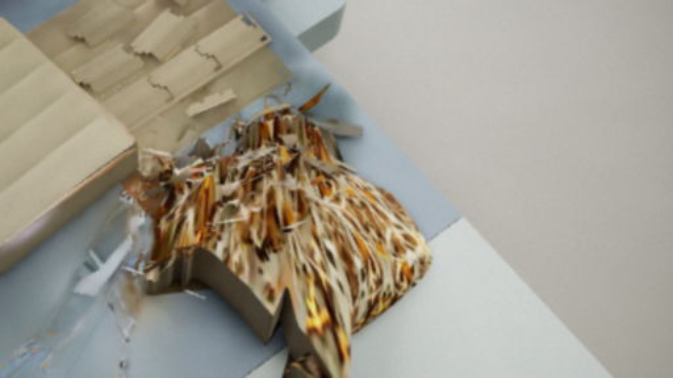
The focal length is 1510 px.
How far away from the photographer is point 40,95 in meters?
2.926

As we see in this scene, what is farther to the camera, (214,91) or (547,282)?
(547,282)

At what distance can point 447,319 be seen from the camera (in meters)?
2.982

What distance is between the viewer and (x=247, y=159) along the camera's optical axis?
2.984m

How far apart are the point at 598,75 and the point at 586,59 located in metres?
0.058

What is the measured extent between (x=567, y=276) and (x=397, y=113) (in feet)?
2.070

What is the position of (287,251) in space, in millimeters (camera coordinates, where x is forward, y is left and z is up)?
(2835, 93, -117)

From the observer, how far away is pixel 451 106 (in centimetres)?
410.3

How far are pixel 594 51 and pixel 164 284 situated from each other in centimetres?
180.5

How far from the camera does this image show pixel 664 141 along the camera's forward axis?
4.148m

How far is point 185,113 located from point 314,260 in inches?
18.59

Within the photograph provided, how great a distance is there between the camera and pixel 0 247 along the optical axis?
9.065ft

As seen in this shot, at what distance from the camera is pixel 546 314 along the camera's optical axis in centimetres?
301.8

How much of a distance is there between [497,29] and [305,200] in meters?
1.490

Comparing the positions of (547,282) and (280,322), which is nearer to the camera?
(280,322)

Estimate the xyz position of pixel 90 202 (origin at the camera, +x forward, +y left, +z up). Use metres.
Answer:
(2.976, 0.486, -0.027)

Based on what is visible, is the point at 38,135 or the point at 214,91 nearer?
the point at 38,135

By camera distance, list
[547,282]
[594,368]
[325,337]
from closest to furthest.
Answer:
[325,337] < [594,368] < [547,282]

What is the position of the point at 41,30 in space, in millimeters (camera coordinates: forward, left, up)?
(3161, 618, 332)

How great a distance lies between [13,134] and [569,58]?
187.8 centimetres

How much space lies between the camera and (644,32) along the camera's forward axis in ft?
14.156

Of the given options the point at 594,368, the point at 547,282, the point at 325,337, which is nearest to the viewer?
the point at 325,337

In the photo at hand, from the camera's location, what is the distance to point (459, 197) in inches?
156.40
